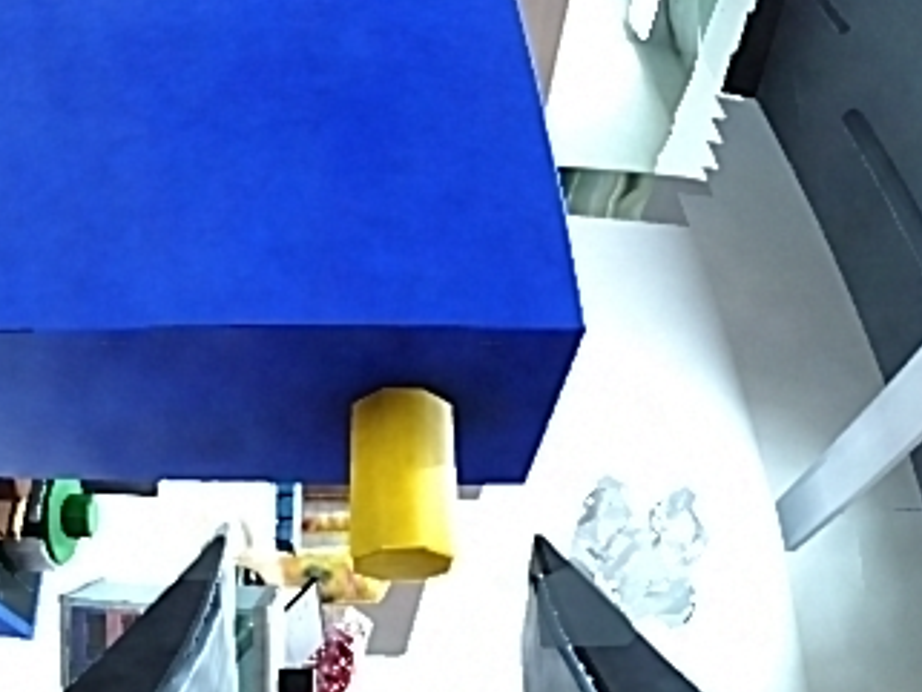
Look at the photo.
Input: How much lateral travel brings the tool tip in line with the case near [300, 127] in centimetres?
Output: left: 1.4 cm
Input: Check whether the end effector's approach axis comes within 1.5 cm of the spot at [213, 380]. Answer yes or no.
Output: no
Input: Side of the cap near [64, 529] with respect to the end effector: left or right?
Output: left
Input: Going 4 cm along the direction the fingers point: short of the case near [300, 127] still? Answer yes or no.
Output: yes
